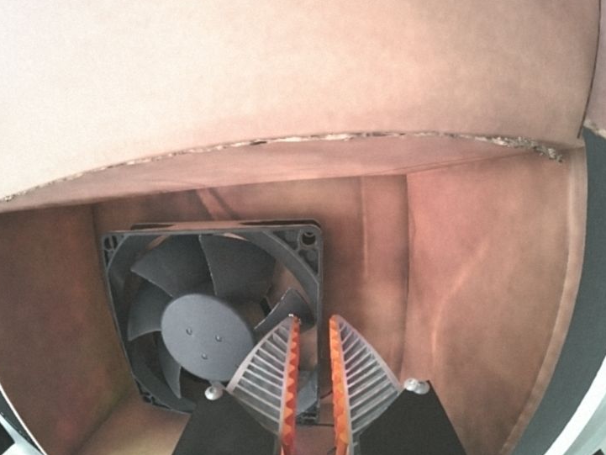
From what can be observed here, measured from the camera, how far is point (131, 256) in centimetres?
9.5

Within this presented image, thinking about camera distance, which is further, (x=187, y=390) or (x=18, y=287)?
(x=187, y=390)

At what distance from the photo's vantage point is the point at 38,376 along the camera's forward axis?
0.062 meters

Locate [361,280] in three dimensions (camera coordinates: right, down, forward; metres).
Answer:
(0.026, 0.023, 0.114)

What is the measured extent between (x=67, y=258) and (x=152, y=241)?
56mm

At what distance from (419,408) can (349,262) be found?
70 millimetres

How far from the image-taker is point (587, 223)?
0.107m

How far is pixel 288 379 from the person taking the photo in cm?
6.5

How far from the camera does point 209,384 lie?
124mm

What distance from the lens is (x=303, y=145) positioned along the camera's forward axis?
32 mm

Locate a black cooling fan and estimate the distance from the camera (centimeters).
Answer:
[218,330], 9.3 centimeters

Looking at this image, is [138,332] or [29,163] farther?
[138,332]

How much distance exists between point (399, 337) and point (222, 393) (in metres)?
0.091

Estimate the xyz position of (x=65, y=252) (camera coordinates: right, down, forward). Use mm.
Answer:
(-116, 13, 95)

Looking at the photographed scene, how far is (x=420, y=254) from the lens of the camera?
0.321 ft

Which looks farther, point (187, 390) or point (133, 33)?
point (187, 390)

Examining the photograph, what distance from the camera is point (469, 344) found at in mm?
60

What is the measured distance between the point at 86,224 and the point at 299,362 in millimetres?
133
